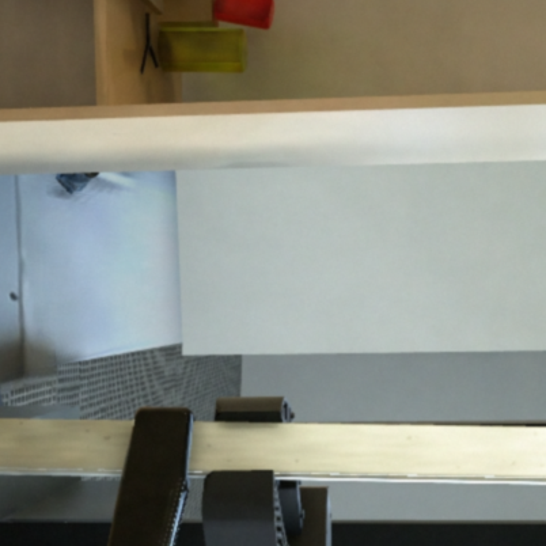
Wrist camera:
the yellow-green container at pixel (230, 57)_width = 7 centimeters.
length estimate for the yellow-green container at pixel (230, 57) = 15 centimeters.
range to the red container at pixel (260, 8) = 153 centimeters.
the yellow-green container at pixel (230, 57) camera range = 154 centimeters.
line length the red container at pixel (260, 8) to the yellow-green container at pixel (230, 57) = 9 centimeters.
